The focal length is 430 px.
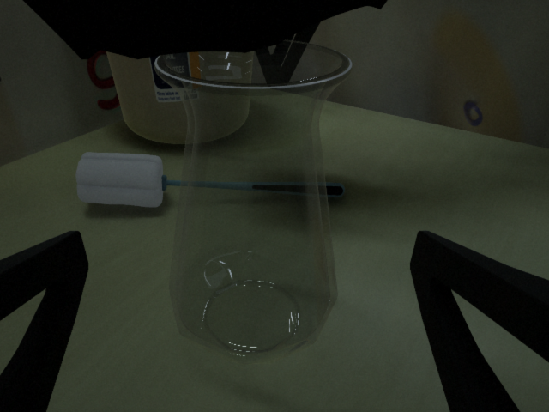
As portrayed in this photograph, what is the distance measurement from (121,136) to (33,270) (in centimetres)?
48.2

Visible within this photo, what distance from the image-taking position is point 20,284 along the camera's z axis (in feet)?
0.303

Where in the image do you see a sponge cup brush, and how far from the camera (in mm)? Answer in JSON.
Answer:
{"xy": [118, 181], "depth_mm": 376}

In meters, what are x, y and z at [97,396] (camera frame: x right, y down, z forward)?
(-0.102, 0.110, 0.240)

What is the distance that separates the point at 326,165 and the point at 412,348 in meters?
0.257

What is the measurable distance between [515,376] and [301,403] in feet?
0.434

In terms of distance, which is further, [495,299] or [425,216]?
[425,216]

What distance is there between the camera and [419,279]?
0.126 meters

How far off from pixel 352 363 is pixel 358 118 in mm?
424

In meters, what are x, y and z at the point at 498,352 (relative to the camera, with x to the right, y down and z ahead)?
(0.143, 0.094, 0.280)

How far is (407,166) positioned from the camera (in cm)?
49.7

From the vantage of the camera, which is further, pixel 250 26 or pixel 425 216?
pixel 425 216

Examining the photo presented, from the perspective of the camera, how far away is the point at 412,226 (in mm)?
396

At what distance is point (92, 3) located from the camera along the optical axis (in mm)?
16

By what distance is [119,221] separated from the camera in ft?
1.271

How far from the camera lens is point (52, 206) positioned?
1.326 ft

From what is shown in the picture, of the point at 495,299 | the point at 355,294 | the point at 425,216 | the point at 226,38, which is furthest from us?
the point at 425,216

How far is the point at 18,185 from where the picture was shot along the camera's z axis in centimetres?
43.4

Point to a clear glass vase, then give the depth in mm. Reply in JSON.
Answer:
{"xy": [244, 313], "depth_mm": 220}
